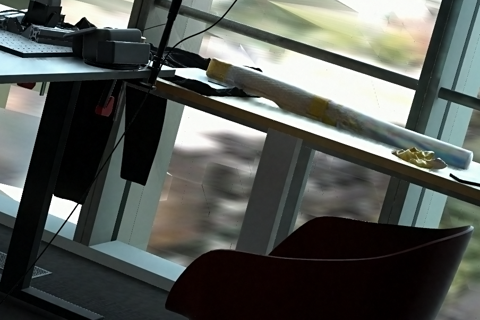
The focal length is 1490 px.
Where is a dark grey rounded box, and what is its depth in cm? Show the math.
Pixel: (100, 45)
Edge pixels: (106, 69), (108, 28)
Size in pixels = √((108 − 106)² + (69 − 28)²) = 41 px
Physical size ≈ 10.6 cm
Depth = focal length × physical size ÷ size in pixels = 1490 × 10.6 ÷ 41 = 385.2 cm
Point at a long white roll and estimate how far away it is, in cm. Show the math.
Pixel: (296, 95)
Edge pixels: (208, 66), (470, 165)
Size in pixels = √((470 − 208)² + (165 − 66)²) = 280 px
Physical size ≈ 84.4 cm
Depth = focal length × physical size ÷ size in pixels = 1490 × 84.4 ÷ 280 = 449.1 cm
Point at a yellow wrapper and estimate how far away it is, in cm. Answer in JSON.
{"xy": [410, 156], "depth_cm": 407.8}
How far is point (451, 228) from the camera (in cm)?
337.0
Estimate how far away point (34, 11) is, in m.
4.045
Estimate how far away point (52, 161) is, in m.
4.302
